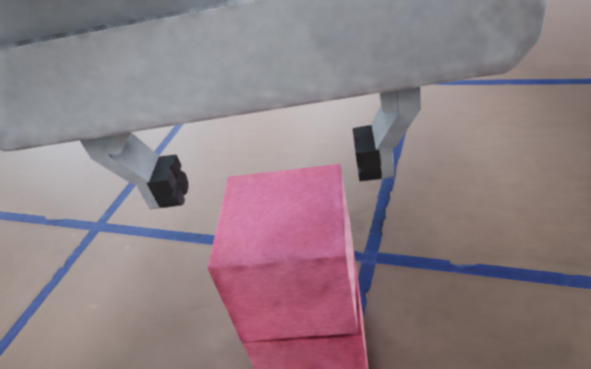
<question>How far does the pink block near (295, 232) sit from pixel (119, 21)? [centimetres] No need to be exact. Number only.</question>
<answer>10</answer>
<question>How far does pixel (236, 282) sit from pixel (33, 35)? [centimetres] No need to be exact. Number only.</question>
<answer>12</answer>
<question>How far does pixel (247, 175) sit from pixel (449, 140)? [centimetres] No need to be exact. Number only.</question>
<answer>24</answer>
<question>How far does pixel (212, 32) sit from pixel (18, 25)? [centimetres] No need to be exact. Number only.</question>
<answer>6</answer>
<question>If I'm looking through this camera, how far away is pixel (119, 21)? [centimetres] No need to be exact. Number only.</question>
<answer>14</answer>
<question>Check if pixel (247, 175) is closer to camera than the pink block near (295, 232). (Y/N)</question>
<answer>N</answer>
<question>What depth does the camera see pixel (18, 25) at? [centimetres] No need to be exact. Number only.</question>
<answer>15</answer>
<question>Ranking pixel (236, 282) and pixel (33, 35) by distance from the camera, which comes out farther?</question>
<answer>pixel (236, 282)</answer>
